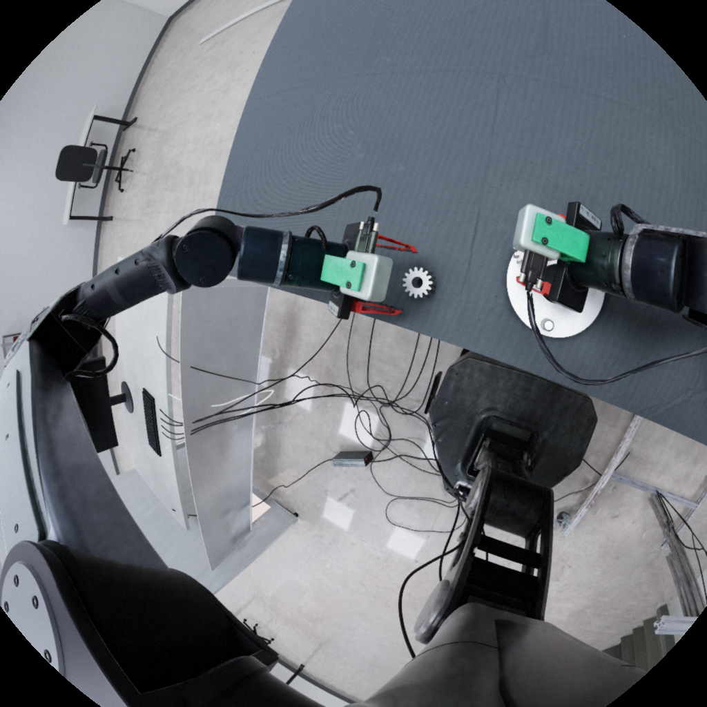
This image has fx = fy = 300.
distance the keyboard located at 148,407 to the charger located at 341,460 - 1050 millimetres
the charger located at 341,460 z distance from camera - 1555 millimetres
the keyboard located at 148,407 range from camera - 1226 millimetres
